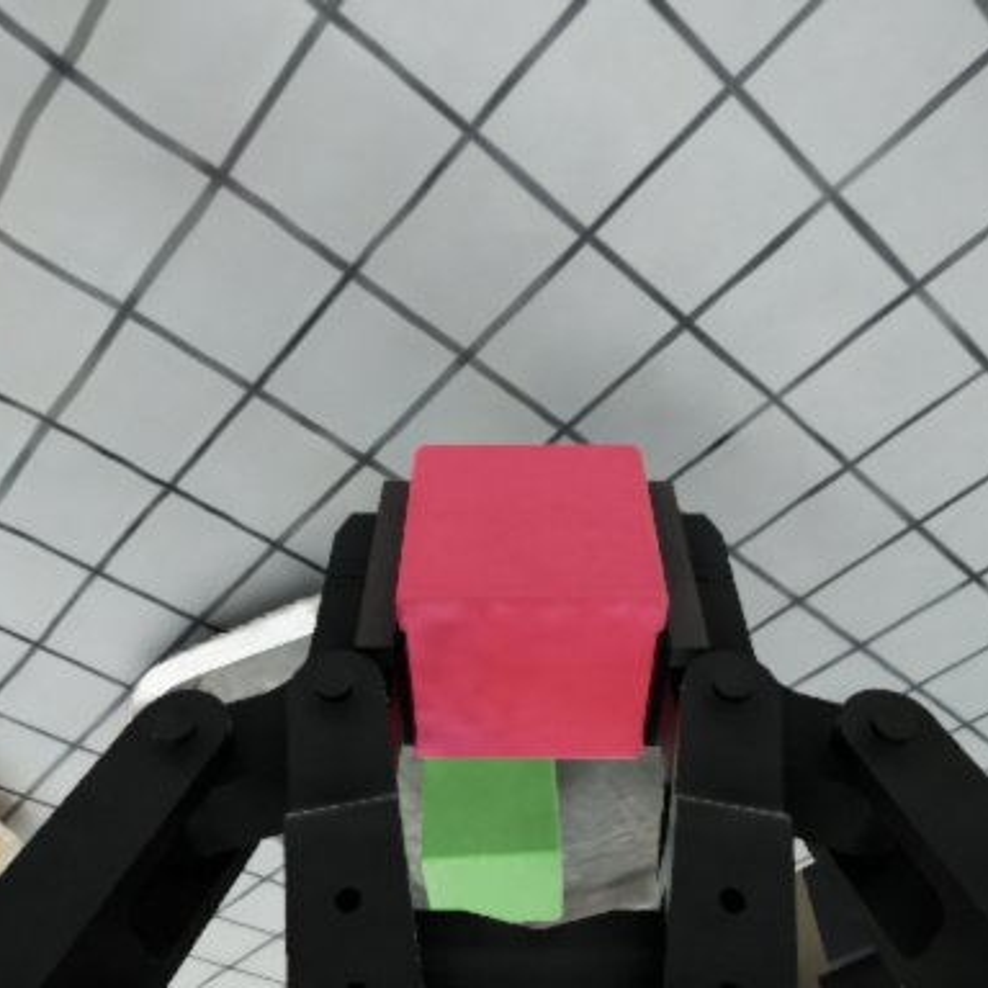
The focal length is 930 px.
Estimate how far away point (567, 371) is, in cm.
26.2
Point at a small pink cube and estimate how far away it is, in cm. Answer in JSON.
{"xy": [528, 634], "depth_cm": 12.4}
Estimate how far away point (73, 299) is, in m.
0.242
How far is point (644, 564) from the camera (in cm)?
12.5
